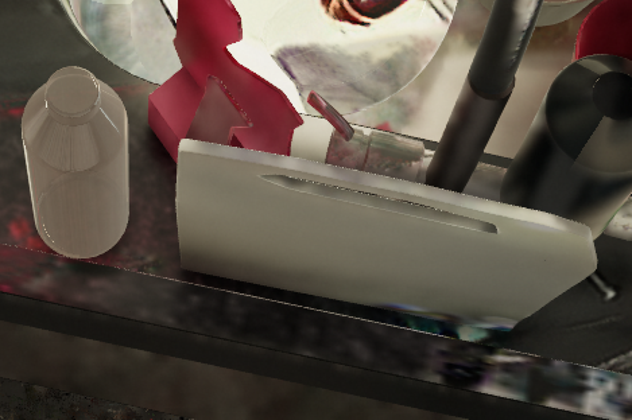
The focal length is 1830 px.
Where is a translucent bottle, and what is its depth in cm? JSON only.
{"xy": [76, 166], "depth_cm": 87.1}
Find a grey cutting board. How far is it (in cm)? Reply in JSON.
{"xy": [218, 222], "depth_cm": 84.9}
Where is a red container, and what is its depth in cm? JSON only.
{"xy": [210, 102], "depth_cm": 88.9}
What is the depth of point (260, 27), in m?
1.143
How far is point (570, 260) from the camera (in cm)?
76.1
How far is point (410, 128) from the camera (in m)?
1.179
